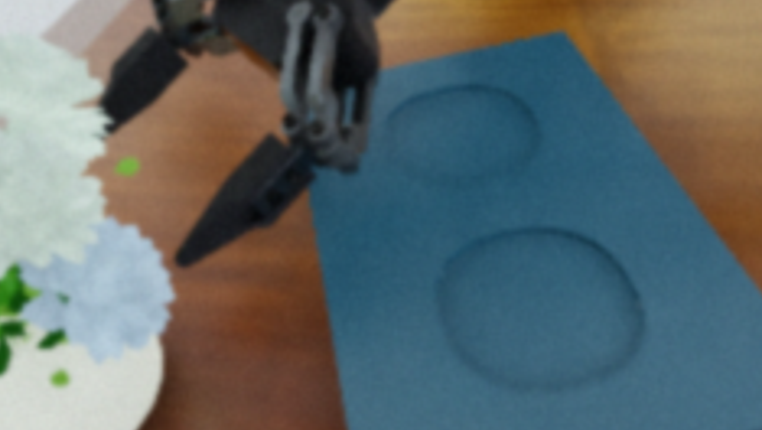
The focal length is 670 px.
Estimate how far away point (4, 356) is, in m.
0.228
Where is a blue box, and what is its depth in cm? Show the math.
Location: (519, 314)
Endpoints: (332, 336), (729, 247)
Size in the image = √((729 − 332)² + (336 − 247)²) = 407 px
Actual size ≈ 14.8 cm
Depth = focal length × actual size ÷ size in the image = 670 × 14.8 ÷ 407 = 24.4 cm
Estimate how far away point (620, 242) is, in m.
0.254
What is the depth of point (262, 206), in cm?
24.3
